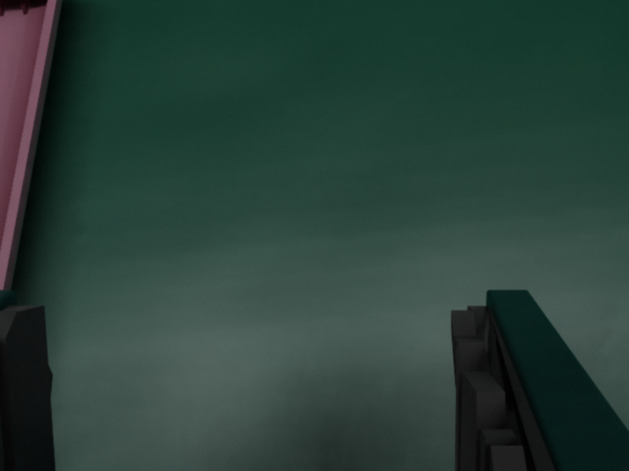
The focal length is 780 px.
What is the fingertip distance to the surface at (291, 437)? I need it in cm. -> 5.0
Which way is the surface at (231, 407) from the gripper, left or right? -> left
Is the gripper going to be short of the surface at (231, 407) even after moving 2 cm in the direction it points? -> Yes.
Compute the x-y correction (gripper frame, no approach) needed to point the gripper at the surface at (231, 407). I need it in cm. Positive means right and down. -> -1.1, 2.3
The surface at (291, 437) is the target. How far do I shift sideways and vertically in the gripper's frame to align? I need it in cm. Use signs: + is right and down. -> -0.1, 2.7
